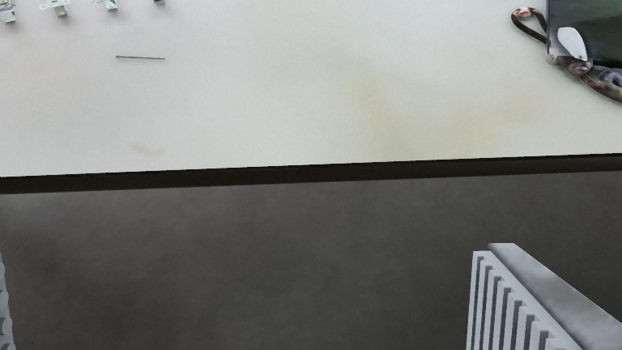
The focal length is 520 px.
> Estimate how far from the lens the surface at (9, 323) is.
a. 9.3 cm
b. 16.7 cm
a. 9.3 cm
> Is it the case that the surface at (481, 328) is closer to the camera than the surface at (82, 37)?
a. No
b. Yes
b. Yes
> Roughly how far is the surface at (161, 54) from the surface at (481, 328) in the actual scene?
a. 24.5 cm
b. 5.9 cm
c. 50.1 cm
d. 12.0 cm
c. 50.1 cm
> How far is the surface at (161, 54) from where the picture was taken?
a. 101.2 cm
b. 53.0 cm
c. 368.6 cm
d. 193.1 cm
b. 53.0 cm
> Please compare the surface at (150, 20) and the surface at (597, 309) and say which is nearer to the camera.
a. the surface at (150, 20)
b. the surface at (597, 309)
b. the surface at (597, 309)
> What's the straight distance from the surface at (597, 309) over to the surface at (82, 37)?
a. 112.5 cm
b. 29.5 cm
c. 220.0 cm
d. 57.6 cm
d. 57.6 cm
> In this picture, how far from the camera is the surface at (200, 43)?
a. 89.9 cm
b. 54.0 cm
b. 54.0 cm
